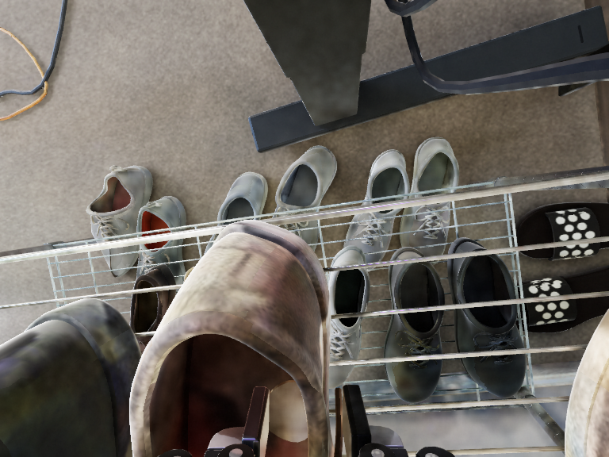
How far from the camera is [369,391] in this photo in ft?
2.530

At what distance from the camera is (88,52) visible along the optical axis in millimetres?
838

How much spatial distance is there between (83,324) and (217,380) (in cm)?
8.7

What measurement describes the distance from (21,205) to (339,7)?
98.4cm

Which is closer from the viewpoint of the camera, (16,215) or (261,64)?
(261,64)

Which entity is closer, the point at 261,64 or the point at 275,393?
the point at 275,393

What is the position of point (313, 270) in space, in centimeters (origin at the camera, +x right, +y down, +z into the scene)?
(0.5, 2.2, 18.6)

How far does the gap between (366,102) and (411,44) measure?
36.2cm

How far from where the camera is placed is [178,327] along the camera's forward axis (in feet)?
0.393

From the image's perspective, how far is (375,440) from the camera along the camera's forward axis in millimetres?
130

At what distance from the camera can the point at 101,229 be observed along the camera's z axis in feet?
2.548

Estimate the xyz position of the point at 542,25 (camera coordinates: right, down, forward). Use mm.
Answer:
(443, -377, 654)

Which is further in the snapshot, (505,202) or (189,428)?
(505,202)

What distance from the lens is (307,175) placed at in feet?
2.492

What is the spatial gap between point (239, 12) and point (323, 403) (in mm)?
854

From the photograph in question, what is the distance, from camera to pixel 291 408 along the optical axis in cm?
18.7

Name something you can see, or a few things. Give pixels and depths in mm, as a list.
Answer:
- grey trainer (321, 170): 707 mm
- wire shoe rack (530, 183): 195 mm

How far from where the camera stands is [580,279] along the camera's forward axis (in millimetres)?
711
